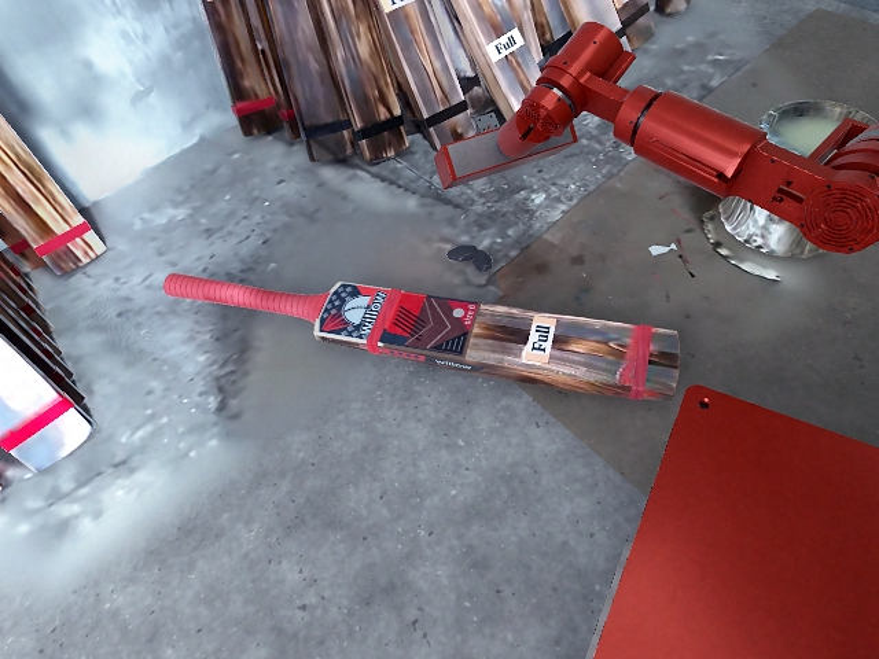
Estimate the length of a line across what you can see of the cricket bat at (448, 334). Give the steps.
Real size ≈ 85.1 cm
Edge pixels: (166, 294), (679, 368)
Size in pixels = sqrt((679 - 166)^2 + (368 - 294)^2) = 518 px
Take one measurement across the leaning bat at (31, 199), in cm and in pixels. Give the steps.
Real size ≈ 10.6 cm
Edge pixels: (6, 219), (54, 181)
Size in pixels = sqrt((54 - 6)^2 + (219 - 181)^2) = 61 px
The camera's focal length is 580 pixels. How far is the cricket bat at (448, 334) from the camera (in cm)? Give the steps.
Distance from the camera = focal length * real size / size in pixels = 580 * 85.1 / 518 = 95.3 cm
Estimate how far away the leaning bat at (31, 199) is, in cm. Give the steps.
Distance from the camera = focal length * real size / size in pixels = 580 * 10.6 / 61 = 100.8 cm
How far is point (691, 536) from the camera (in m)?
0.48
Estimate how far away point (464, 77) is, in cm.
126.6
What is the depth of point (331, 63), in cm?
118.5
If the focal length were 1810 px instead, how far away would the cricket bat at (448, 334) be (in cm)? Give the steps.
Distance from the camera = focal length * real size / size in pixels = 1810 * 85.1 / 518 = 297.4 cm
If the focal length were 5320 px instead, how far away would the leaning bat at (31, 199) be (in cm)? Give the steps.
Distance from the camera = focal length * real size / size in pixels = 5320 * 10.6 / 61 = 924.5 cm
